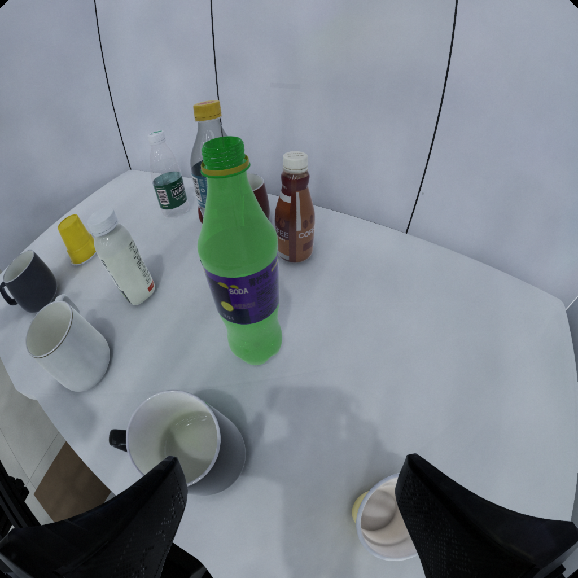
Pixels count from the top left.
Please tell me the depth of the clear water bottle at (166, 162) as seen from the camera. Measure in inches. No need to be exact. Approximately 17 in
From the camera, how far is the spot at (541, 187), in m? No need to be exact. Approximately 0.28 m
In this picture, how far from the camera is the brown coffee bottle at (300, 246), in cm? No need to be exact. Approximately 40 cm
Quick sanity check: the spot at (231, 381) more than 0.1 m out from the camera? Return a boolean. True
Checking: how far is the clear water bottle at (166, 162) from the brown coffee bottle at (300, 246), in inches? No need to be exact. Approximately 11 in
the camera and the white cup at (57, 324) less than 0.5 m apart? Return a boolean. True
